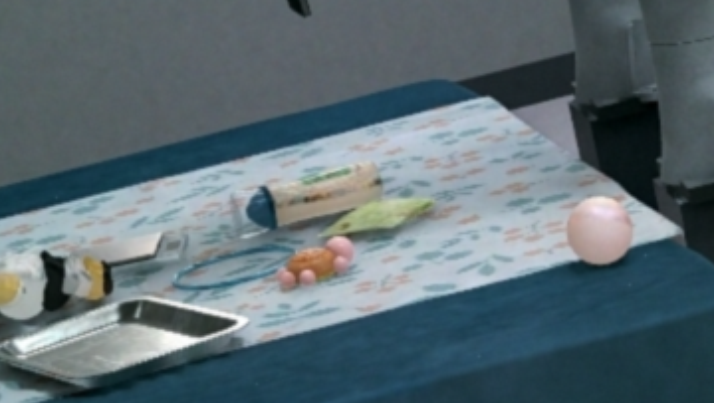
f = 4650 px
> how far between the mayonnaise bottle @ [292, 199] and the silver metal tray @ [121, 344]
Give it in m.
0.40
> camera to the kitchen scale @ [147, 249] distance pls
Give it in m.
4.81
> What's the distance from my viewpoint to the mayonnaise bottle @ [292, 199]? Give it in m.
4.82
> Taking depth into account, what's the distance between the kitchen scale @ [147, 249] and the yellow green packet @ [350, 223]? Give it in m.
0.22
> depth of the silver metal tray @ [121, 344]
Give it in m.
4.48
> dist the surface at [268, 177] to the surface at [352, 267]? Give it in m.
0.54
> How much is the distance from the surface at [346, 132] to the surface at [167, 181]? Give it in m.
0.22
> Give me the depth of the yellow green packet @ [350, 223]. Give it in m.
4.74
